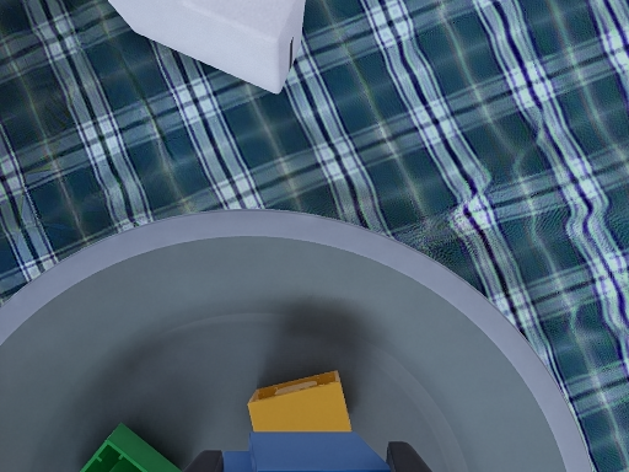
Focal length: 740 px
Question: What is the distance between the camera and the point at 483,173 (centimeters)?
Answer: 26.9 centimeters

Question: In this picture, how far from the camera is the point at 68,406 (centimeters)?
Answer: 27.0 centimeters

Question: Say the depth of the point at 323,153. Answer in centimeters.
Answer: 27.0 centimeters

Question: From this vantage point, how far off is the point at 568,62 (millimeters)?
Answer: 276 millimeters

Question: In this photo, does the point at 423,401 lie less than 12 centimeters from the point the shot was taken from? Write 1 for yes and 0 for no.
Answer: 0

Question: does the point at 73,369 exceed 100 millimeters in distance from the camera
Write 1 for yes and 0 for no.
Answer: 1

